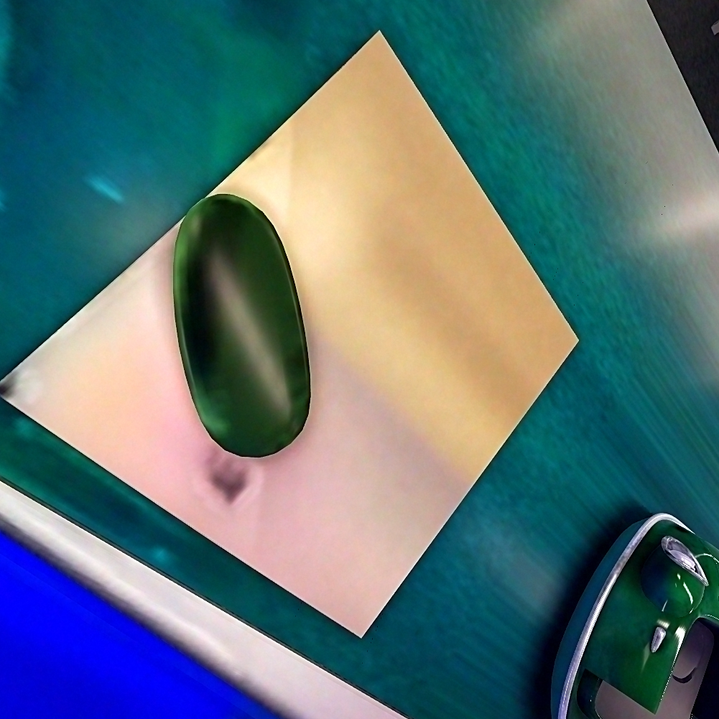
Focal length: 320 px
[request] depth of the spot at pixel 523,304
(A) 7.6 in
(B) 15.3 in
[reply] A
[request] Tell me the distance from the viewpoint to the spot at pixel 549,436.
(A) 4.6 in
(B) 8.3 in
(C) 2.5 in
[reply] B
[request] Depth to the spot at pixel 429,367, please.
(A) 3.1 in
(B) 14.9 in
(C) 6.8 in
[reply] C
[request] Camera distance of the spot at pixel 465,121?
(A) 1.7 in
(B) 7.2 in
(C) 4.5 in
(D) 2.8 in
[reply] B
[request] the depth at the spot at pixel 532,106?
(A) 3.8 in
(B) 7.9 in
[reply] B
